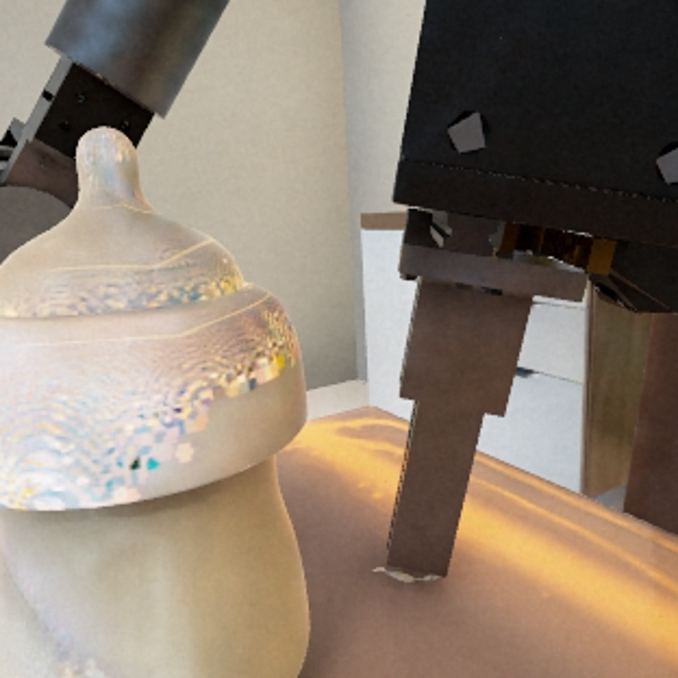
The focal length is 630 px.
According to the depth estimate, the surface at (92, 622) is 10.8cm from the camera.
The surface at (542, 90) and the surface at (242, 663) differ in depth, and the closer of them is the surface at (542, 90).
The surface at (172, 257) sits 11.1cm from the camera.
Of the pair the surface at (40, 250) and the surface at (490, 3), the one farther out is the surface at (40, 250).
